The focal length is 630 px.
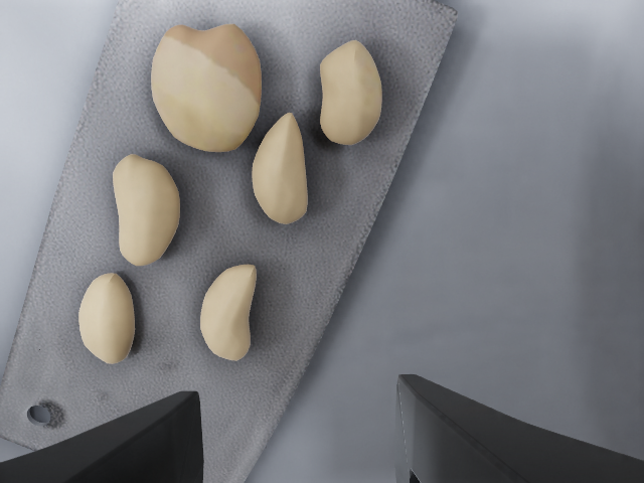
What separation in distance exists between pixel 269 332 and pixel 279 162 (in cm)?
6.1

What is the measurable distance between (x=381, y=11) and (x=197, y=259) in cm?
9.2

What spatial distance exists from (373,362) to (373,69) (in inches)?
3.87

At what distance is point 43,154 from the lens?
19.7 centimetres

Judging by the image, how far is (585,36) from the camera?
0.184 m

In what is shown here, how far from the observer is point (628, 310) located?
0.683 feet

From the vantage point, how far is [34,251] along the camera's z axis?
0.206 meters

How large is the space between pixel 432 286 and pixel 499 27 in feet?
0.268

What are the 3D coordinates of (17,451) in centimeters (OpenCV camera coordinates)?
(-10.9, 7.5, 22.7)

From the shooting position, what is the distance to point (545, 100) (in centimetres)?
19.0

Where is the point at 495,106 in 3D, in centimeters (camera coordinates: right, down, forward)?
(5.2, -4.1, 19.0)

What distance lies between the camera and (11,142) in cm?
19.6

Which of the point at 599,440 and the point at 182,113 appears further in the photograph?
the point at 599,440

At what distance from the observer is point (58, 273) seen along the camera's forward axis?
0.202 metres

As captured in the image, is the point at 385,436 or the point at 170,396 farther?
the point at 385,436

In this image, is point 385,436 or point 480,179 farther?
point 385,436

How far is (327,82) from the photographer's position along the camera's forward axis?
170 mm

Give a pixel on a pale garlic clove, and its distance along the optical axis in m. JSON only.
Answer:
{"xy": [144, 204], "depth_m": 0.179}
